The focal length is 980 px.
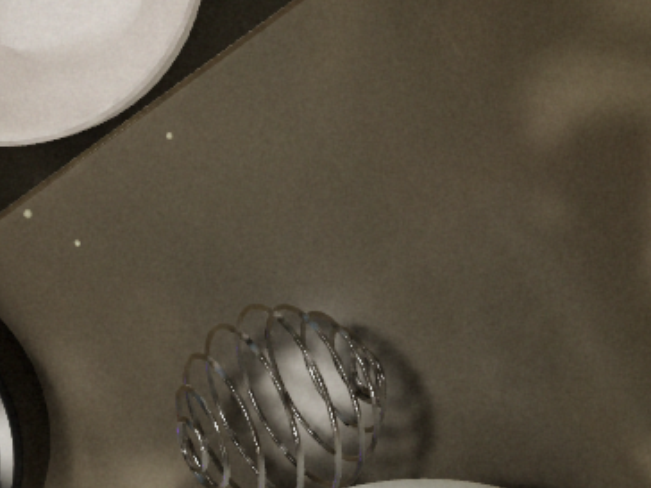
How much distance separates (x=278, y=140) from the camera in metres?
0.264

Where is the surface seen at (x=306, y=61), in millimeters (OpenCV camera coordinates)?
(-5, -48, 262)

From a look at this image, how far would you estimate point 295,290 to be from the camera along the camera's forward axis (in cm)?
26.7

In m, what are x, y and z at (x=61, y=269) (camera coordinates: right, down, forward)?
(-0.071, 0.007, 0.267)

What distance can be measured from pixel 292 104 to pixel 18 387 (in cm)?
10.3

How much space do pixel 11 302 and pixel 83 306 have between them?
0.063 ft

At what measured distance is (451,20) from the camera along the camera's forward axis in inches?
10.27

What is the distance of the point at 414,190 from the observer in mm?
264

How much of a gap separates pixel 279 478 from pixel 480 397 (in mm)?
60

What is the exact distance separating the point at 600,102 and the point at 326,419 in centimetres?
11.4

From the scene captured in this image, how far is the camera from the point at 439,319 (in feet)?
0.876

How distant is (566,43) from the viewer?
26.1 centimetres

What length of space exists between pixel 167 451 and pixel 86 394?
0.089 ft

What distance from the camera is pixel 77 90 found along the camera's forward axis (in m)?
0.436

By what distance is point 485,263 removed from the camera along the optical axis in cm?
26.6

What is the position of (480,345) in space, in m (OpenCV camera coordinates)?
(0.043, 0.028, 0.268)

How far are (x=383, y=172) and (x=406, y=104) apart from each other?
0.062 ft

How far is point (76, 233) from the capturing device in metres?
0.266
